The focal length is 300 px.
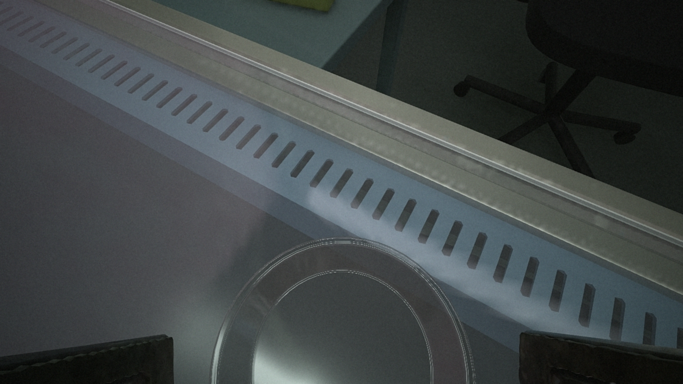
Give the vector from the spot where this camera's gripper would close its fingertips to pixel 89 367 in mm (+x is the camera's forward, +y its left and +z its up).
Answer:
(-29, 47, 15)

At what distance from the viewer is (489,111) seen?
3.877ft

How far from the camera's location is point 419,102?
1199 mm

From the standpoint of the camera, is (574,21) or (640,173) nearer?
(574,21)

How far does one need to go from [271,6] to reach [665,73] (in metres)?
0.771

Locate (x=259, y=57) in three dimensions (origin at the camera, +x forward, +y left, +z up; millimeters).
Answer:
(179, 48, 79)

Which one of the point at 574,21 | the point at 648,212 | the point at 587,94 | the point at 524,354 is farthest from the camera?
the point at 587,94

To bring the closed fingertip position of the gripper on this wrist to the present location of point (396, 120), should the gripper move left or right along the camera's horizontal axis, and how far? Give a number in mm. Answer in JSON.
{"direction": "right", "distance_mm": 27}

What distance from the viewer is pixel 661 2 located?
705 mm

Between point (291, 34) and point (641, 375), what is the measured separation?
399mm

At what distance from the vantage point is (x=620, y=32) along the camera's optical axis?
0.649 meters

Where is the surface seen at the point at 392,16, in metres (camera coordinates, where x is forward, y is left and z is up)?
(0.576, -0.098, 0.332)

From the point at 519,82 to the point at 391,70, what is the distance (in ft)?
2.854

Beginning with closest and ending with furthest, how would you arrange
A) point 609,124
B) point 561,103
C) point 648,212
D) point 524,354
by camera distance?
point 524,354, point 648,212, point 561,103, point 609,124

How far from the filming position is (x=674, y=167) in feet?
3.492

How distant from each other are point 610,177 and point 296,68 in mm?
1284

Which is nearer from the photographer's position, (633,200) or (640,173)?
(633,200)

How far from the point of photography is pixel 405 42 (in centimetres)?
137.7

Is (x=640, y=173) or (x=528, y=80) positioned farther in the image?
(x=528, y=80)

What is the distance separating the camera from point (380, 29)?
1.420 metres

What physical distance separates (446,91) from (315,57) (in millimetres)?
1028

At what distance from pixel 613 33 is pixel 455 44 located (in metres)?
0.803

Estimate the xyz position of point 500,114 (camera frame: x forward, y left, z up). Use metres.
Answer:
(1.173, -0.613, 0.298)

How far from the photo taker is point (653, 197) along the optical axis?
1.006m

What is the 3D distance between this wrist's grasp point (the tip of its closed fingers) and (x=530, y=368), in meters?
0.047

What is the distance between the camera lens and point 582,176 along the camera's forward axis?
5.56 inches

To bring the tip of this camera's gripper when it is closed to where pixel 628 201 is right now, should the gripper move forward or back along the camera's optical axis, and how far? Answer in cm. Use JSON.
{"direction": "forward", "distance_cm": 5.1}
